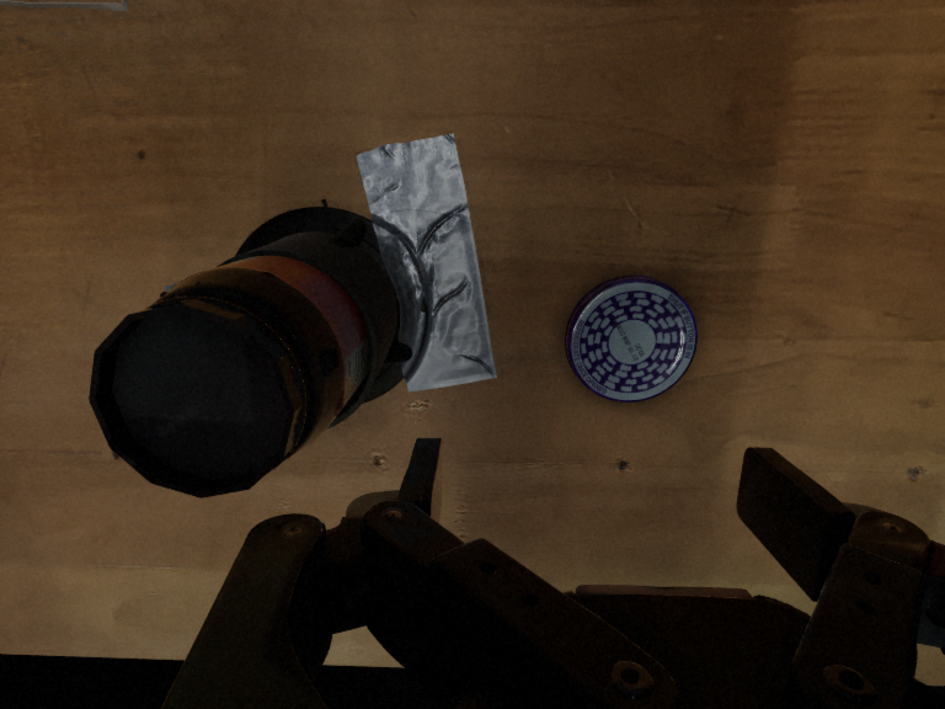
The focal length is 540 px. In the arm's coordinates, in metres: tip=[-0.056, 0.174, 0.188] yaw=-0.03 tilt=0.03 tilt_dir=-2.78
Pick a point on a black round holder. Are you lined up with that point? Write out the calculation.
Black round holder: pixel (368, 281)
Spot straight below the gripper: (545, 344)
Gap right in the picture ≈ -0.084 m
Gap up in the picture ≈ 0.038 m
Picture right, in the arm's axes = (cos(yaw), sin(yaw)) = (cos(-0.03), sin(-0.03)) = (1.000, -0.030)
Picture up, in the arm's axes = (-sin(yaw), cos(yaw)) = (0.030, 1.000)
Move = gap right × picture right + gap up × picture up = -0.084 × (1.000, -0.030) + 0.038 × (0.030, 1.000) = (-0.083, 0.041) m
Target = tip + move = (-0.056, 0.174) + (-0.083, 0.041) = (-0.139, 0.215) m
Distance to move = √((-0.083)² + 0.041²) = 0.093 m
Lined up (within 0.02 m)? 0.093 ≥ 0.02, so no
